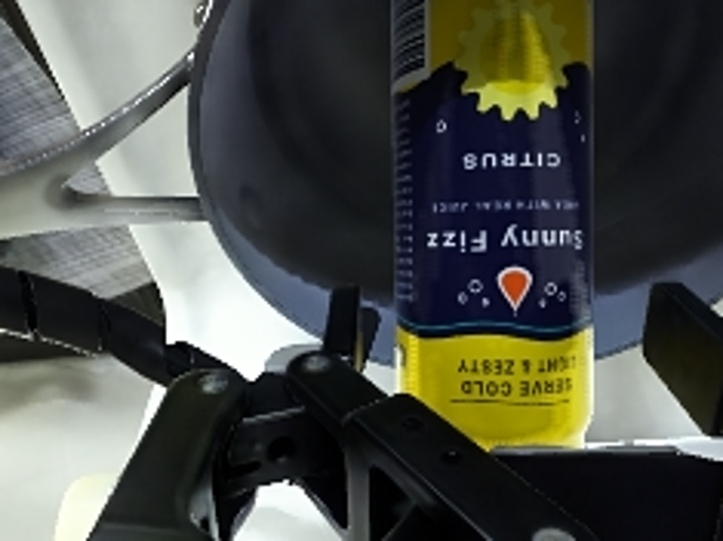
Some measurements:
- Given the spot at pixel (327,398) and the spot at pixel (564,201), return the one farther from the camera.
= spot at pixel (564,201)
- Check whether the distance from the camera to the spot at pixel (72,158) is below 9.3 cm. (Y/N)
= N
- Given the spot at pixel (364,465) and the spot at pixel (463,247), return the one closer to the camera.
= spot at pixel (364,465)
- Range to the spot at pixel (121,517) in centimetres? Number only.
= 8.1
- How far does the spot at pixel (564,201) sit from the spot at pixel (309,19) in centimetres? Number only.
= 11.2
